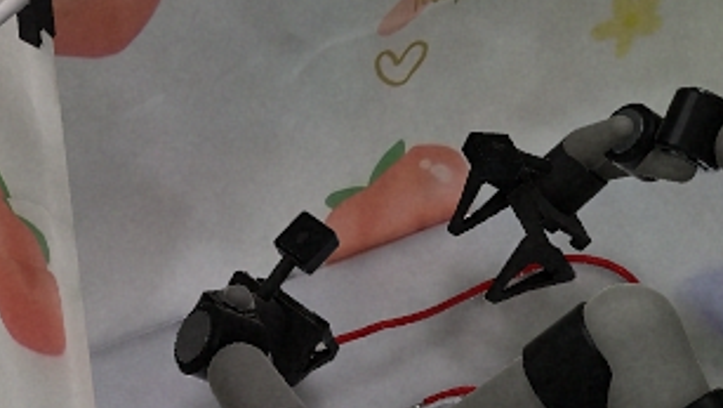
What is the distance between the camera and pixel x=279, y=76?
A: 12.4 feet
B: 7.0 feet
A

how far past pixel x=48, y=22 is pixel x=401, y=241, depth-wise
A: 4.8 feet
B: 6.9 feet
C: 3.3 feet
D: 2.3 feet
A

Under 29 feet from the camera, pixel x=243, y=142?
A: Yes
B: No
A

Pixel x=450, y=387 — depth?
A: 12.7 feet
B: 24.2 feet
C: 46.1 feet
A

